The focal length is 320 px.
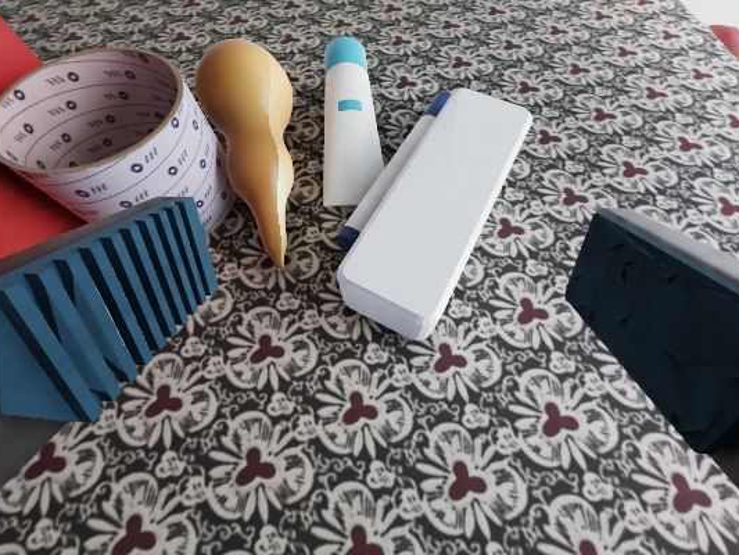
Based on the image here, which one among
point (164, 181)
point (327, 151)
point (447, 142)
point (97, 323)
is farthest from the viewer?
point (327, 151)

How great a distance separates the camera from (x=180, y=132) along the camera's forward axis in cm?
13.8

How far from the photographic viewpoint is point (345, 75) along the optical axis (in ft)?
0.628

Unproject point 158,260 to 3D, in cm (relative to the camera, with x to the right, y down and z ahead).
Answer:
(-4.1, -0.3, 6.3)

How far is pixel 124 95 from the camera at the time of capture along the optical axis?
0.171m

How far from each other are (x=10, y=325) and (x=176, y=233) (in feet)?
0.106

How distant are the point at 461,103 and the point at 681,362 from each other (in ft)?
0.558

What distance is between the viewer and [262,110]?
0.556 feet

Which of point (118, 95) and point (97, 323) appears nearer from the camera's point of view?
point (97, 323)

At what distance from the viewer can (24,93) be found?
146 mm

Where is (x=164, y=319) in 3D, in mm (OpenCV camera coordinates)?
(-41, 8, 65)

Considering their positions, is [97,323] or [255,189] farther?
[255,189]

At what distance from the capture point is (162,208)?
67 millimetres

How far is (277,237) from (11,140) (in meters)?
0.114

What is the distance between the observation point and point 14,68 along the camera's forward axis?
0.165 meters

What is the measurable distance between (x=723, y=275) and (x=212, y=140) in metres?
0.189

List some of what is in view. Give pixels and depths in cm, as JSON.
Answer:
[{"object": "white container", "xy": [361, 158], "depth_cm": 18.5}, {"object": "white rectangular case", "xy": [479, 139], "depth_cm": 16.4}, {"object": "tan gourd", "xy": [243, 106], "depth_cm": 16.6}]

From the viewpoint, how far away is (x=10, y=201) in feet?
0.453
